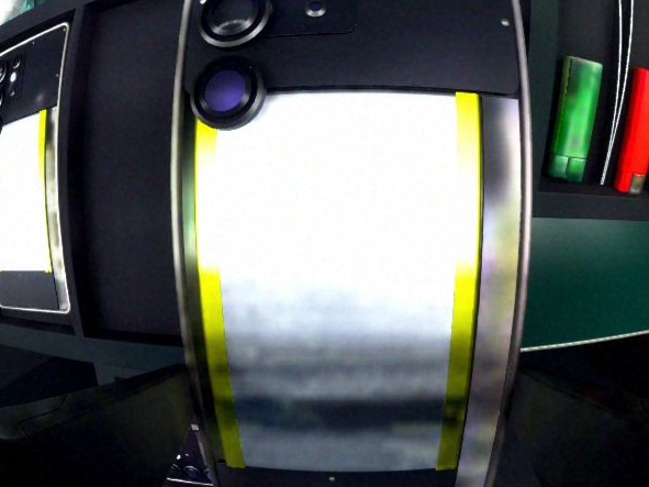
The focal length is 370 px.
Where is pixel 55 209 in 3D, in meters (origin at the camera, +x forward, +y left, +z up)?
(0.163, 0.146, 0.018)

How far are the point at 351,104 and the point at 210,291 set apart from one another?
1.92 inches

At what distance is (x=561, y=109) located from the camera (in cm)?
14.5

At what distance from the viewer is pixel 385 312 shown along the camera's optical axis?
2.93 inches

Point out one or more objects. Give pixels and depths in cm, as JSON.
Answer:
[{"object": "green lighter", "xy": [577, 115], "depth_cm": 14.2}, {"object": "phone", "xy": [398, 358], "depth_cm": 7.5}, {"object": "red lighter", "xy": [635, 167], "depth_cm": 14.9}, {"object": "tweezers", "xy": [617, 76], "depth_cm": 12.9}]

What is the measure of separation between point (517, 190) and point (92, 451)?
9.5 cm

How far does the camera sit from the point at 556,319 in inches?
7.89

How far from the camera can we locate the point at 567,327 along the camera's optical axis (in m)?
0.20

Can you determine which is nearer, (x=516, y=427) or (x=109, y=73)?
(x=516, y=427)

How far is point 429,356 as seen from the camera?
0.245ft

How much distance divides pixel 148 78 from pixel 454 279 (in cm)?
16.8

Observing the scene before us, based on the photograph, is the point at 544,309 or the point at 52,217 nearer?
the point at 52,217

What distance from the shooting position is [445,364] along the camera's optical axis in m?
0.07

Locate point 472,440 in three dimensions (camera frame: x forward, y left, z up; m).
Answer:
(0.078, -0.036, -0.049)

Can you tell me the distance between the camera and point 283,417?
0.08 m

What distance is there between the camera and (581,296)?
0.20 metres

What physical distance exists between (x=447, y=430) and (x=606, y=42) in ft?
0.64

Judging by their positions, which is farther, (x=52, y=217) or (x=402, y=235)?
(x=52, y=217)
